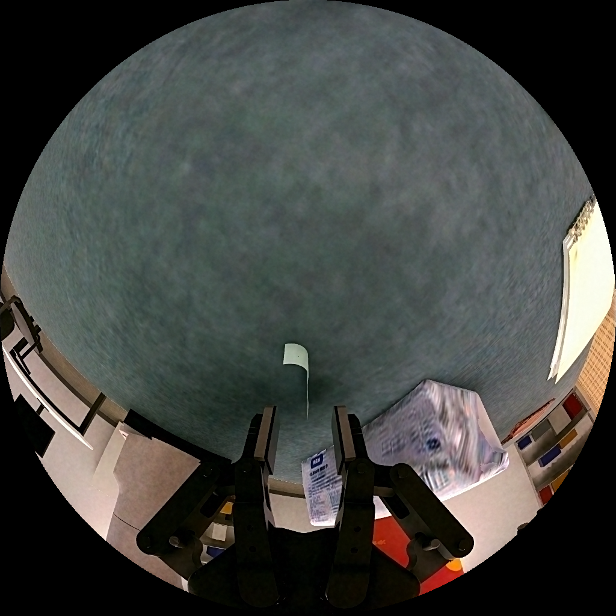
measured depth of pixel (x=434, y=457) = 10.3 cm
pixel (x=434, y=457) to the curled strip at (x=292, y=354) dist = 12.5 cm
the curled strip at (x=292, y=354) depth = 12.0 cm
